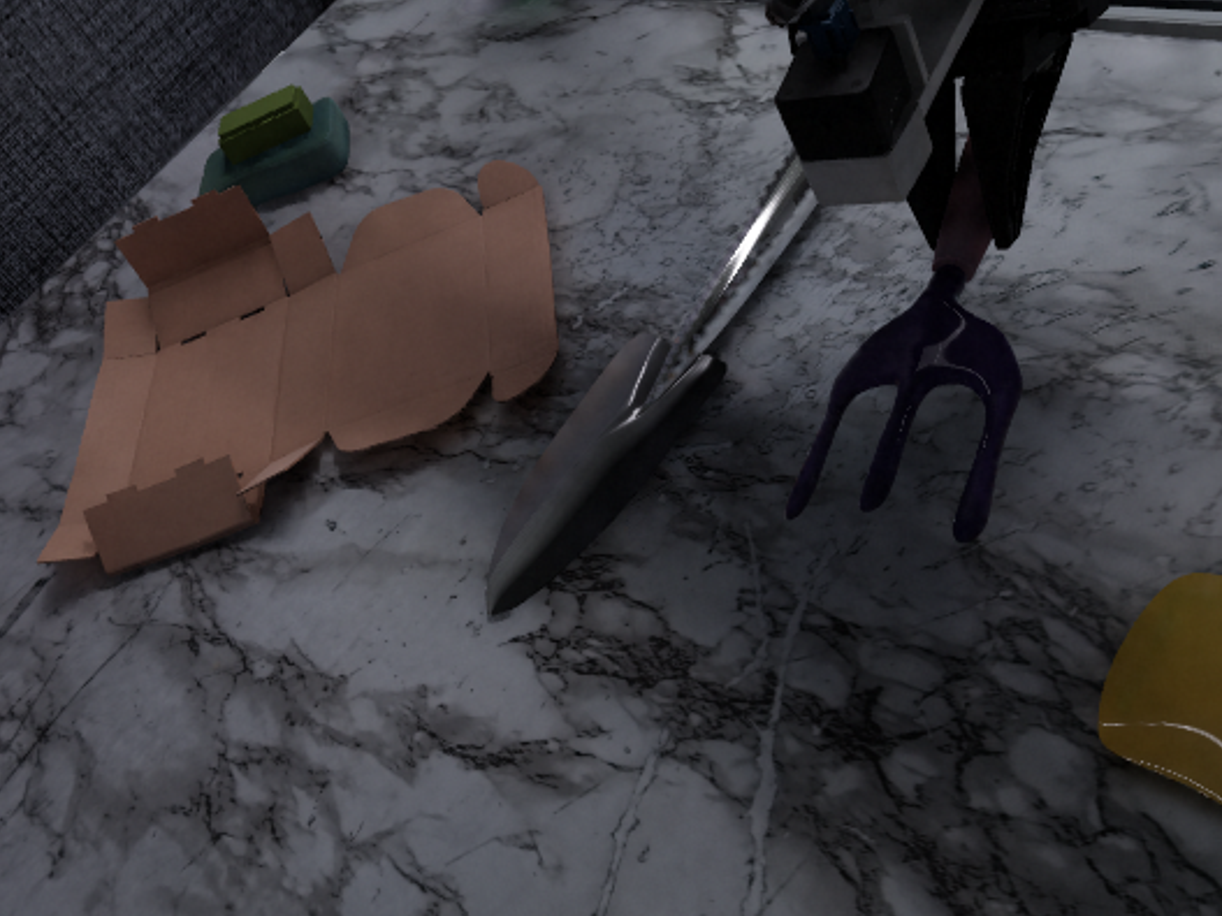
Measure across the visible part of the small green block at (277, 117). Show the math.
Real size ≈ 7.0 cm
Endpoints: (218, 145), (310, 103)
Size in pixels = √((310 − 218)² + (145 − 103)²) = 101 px
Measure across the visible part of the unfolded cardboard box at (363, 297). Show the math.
Real size ≈ 31.8 cm
Endpoints: (85, 423), (546, 215)
Size in pixels = √((546 − 85)² + (423 − 215)²) = 506 px
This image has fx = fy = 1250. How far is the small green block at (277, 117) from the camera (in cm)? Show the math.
Depth = focal length × real size / size in pixels = 1250 × 7.0 / 101 = 86.6 cm
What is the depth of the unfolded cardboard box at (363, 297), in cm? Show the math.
Depth = focal length × real size / size in pixels = 1250 × 31.8 / 506 = 78.6 cm
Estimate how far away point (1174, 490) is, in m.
0.461
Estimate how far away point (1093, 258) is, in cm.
54.4
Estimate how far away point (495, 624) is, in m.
0.560
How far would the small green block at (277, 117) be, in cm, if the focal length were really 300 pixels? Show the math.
Depth = focal length × real size / size in pixels = 300 × 7.0 / 101 = 20.8 cm
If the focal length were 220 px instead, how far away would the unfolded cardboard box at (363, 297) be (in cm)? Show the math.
Depth = focal length × real size / size in pixels = 220 × 31.8 / 506 = 13.8 cm
